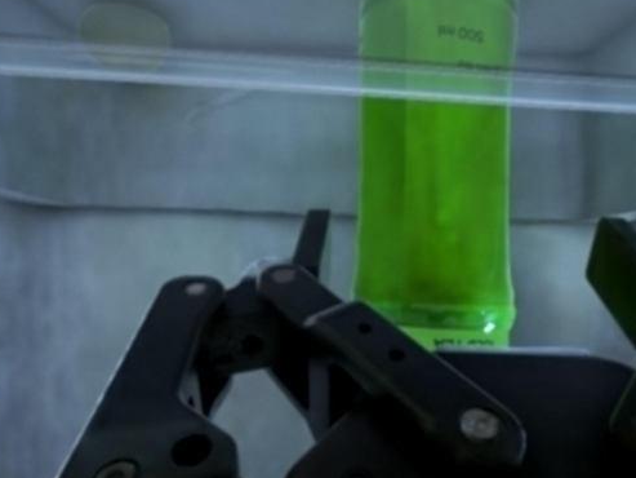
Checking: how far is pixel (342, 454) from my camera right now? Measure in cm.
around 7.7 centimetres
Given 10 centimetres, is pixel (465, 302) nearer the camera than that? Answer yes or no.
no
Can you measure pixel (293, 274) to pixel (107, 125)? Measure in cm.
around 22.9 centimetres
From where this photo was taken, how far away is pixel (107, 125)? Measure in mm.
around 305 millimetres
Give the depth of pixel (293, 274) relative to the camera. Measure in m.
around 0.119 metres
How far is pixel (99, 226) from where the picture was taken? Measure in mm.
around 305 millimetres
